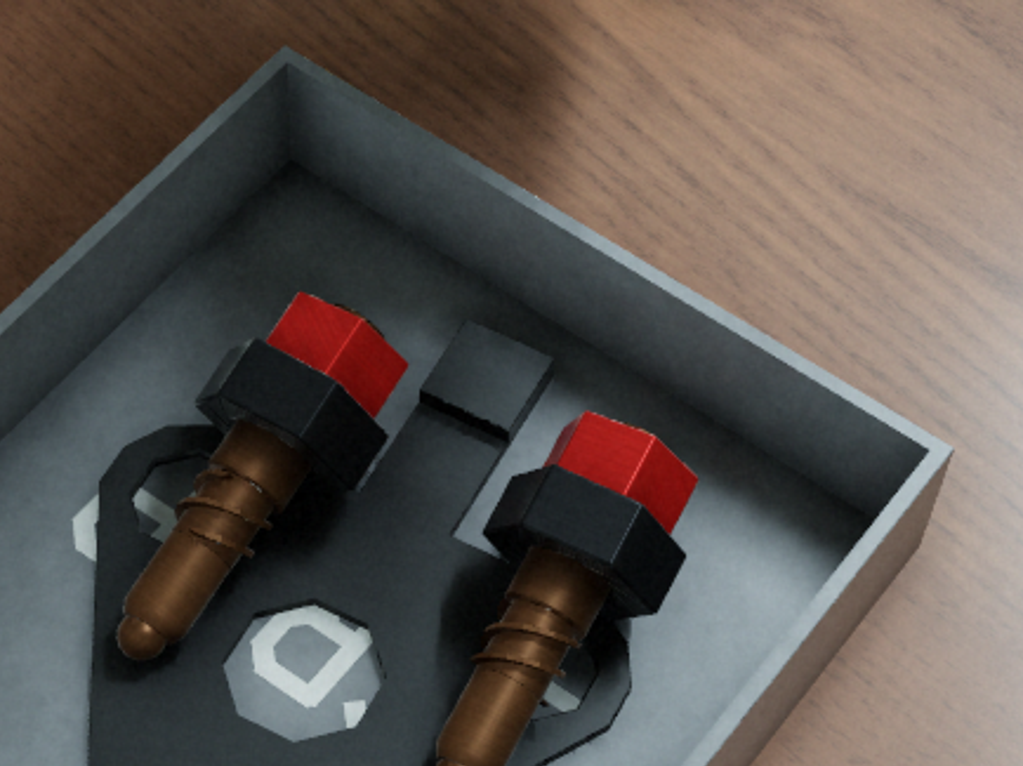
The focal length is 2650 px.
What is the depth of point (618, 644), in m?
0.597
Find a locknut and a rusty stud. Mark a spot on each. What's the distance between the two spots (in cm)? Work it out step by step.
Locknut: pixel (331, 354), depth ≈ 58.7 cm
Rusty stud: pixel (477, 724), depth ≈ 56.6 cm
Difference in the image plane ≈ 8.7 cm
Depth difference = 58.7 − 56.6 = 2.1 cm
Distance = √(difference in the image plane² + depth difference²) = √(8.7² + 2.1²) = 8.9 cm
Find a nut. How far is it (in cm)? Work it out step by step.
Location: (529, 500)
Edge pixels: (502, 495), (670, 586)
Size in the image = √((670 − 502)² + (586 − 495)²) = 191 px
Physical size ≈ 4.2 cm
Distance = focal length × physical size ÷ size in the image = 2650 × 4.2 ÷ 191 = 58.3 cm
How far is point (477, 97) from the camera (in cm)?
69.0
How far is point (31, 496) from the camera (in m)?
0.614
